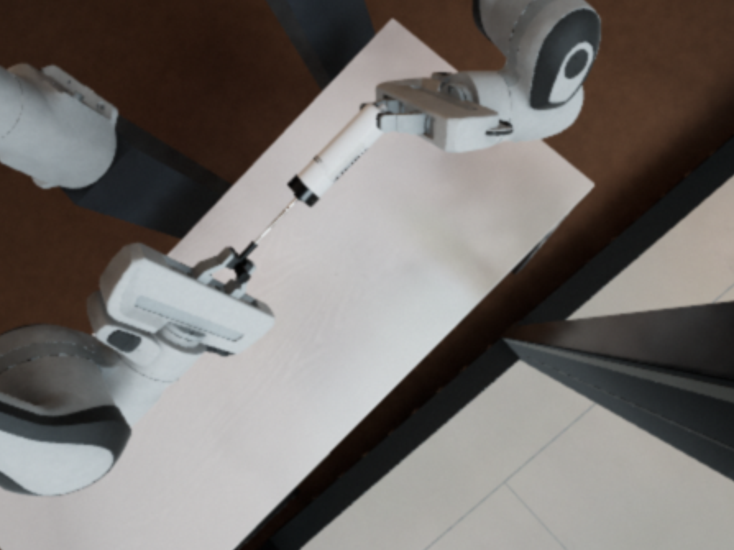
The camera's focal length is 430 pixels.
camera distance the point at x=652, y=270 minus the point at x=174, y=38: -0.52 m.
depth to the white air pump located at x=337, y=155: 0.51 m.
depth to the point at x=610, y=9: 1.47 m.
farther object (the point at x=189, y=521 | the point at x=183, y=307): The point at x=189, y=521.
